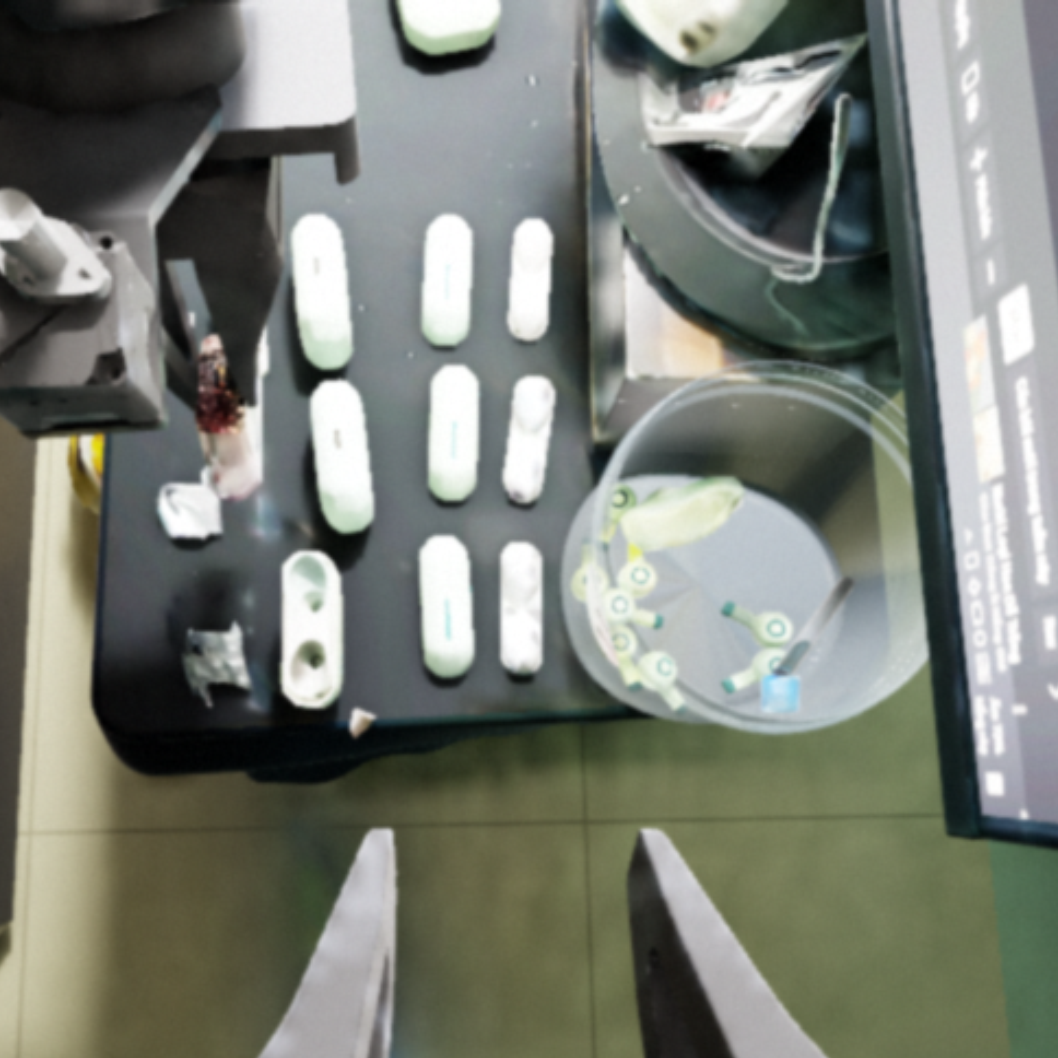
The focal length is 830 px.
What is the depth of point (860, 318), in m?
0.29
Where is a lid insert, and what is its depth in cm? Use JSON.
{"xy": [516, 600], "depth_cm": 34.9}
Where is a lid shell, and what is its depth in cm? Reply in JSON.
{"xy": [451, 261], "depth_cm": 35.6}
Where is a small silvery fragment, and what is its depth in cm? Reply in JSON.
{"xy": [204, 516], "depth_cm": 34.7}
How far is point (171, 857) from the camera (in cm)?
59.2
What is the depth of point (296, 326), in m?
0.36
